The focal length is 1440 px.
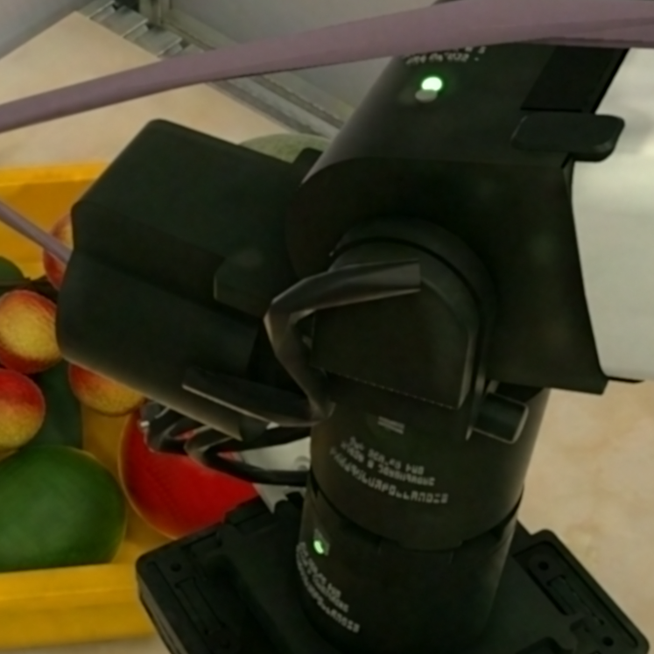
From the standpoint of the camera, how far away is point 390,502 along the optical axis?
0.35 m

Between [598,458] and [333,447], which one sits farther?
[598,458]

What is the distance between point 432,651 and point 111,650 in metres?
0.26

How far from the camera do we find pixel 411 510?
35.3cm

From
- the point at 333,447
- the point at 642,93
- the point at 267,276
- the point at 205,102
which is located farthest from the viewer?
the point at 205,102

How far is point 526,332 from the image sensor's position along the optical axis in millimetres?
287

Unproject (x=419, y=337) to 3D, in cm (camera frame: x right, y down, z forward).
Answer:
(1.8, 0.2, 28.1)

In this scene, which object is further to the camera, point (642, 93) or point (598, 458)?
point (598, 458)

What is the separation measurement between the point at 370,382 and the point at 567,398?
1.479ft

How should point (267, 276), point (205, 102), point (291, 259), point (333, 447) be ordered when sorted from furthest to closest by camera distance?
1. point (205, 102)
2. point (333, 447)
3. point (267, 276)
4. point (291, 259)

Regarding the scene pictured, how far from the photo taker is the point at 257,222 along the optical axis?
0.34 metres

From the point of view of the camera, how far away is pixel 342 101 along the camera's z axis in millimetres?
939

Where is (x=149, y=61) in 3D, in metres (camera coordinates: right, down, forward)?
(-0.110, -0.164, 0.886)

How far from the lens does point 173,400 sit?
0.37m

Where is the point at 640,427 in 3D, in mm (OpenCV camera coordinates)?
(154, 49, 723)

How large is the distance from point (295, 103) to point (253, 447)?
21.48 inches

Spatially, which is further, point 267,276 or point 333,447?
point 333,447

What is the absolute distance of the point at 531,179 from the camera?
25.9 cm

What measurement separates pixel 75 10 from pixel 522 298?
0.73m

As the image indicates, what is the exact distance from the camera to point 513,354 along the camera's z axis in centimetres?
29.3

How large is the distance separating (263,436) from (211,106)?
0.47 meters

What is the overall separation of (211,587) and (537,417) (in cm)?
13.1

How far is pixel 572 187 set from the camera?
10.24 inches
